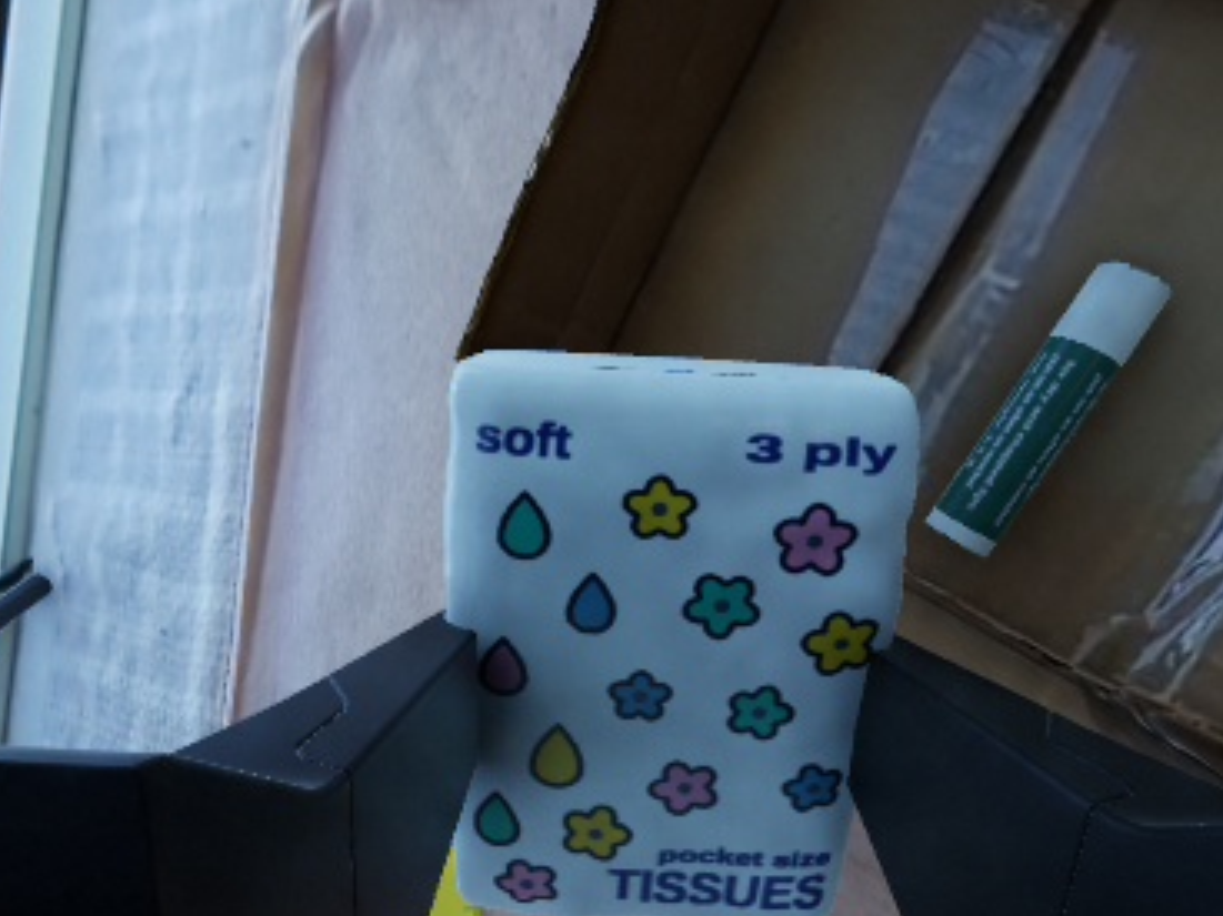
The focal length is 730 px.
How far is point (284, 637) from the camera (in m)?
0.311
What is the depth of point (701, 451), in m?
0.082
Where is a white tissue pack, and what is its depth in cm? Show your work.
Pixel: (618, 701)
Edge pixels: (473, 630), (872, 651)
Span in the image = √((872 - 473)² + (651 - 630)²) = 400 px
True span ≈ 4.9 cm
Distance = focal length · true span / span in the image = 730 · 4.9 / 400 = 8.9 cm
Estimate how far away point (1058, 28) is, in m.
0.189
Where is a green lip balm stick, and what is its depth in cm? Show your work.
Pixel: (981, 514)
Edge pixels: (953, 542), (1088, 347)
Span in the image = √((1088 - 953)² + (542 - 347)²) = 237 px
True span ≈ 5.3 cm
Distance = focal length · true span / span in the image = 730 · 5.3 / 237 = 16.3 cm
